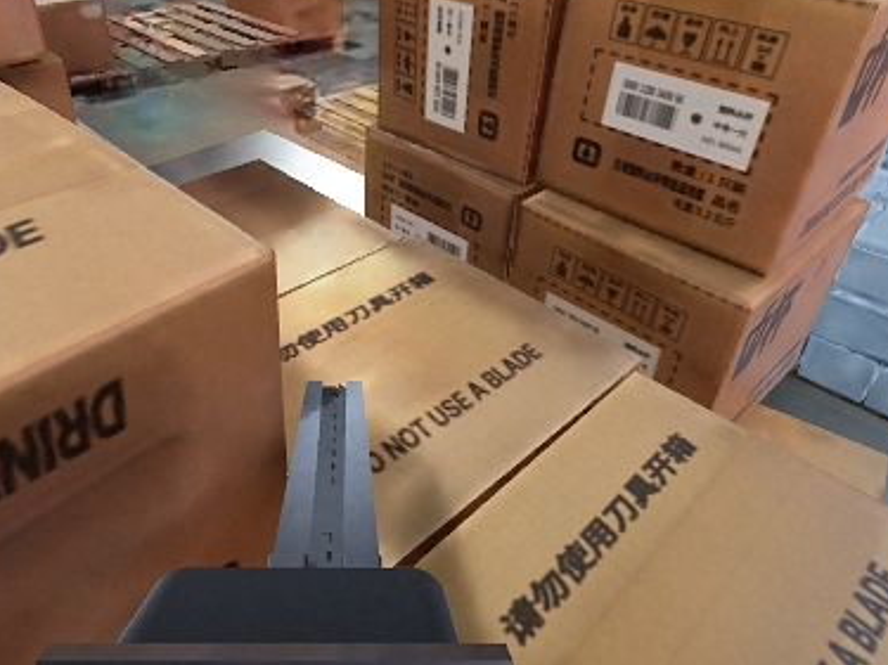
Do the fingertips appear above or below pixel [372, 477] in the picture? Above.
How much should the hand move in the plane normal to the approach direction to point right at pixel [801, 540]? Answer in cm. Right: 13.7 centimeters; down: 6.4 centimeters.
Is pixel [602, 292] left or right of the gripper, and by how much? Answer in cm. Right: 13.2 centimeters.
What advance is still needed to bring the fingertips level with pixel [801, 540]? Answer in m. 0.026 meters.
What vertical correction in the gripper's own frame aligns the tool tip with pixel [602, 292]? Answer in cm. Down: 6.1 centimeters.
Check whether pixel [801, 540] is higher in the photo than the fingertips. No.
